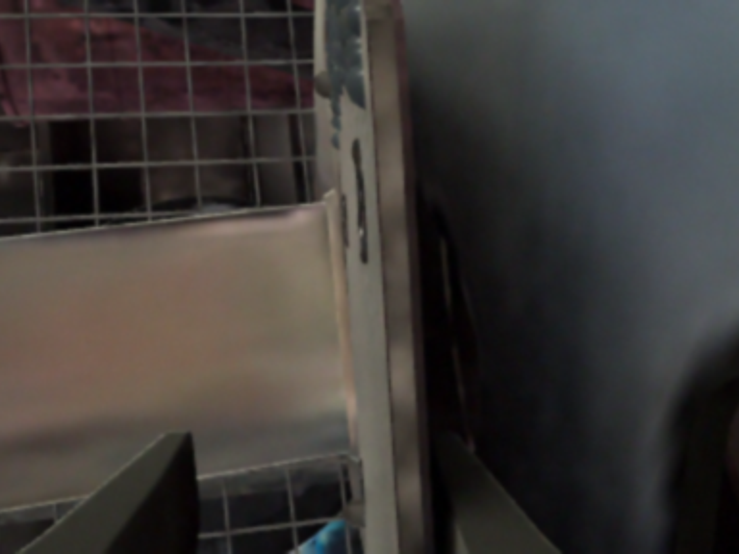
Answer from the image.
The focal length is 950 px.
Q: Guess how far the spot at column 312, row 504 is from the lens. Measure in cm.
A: Close to 135.7 centimeters.
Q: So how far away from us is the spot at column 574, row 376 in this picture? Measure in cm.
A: 12.6 centimeters or so.
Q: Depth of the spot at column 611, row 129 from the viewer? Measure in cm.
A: I'd say 11.7 centimeters.
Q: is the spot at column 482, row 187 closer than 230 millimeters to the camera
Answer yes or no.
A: yes
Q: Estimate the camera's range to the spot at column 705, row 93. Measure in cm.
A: 10.7 centimeters, roughly.
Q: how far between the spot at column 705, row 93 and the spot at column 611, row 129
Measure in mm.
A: 13 millimeters or so.
